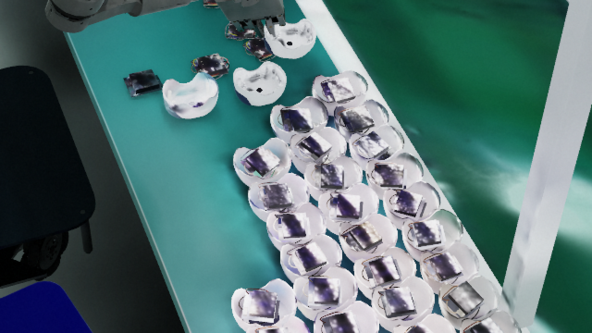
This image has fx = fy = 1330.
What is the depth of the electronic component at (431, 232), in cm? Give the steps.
Actual span ≈ 9.4 cm
Edges: (404, 244), (460, 221)
Span in pixels = √((460 - 404)² + (244 - 221)²) = 61 px
Distance = focal length · actual span / span in pixels = 1330 · 9.4 / 61 = 205.0 cm
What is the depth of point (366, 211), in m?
2.078
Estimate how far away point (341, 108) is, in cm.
219.8
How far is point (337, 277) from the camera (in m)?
1.968
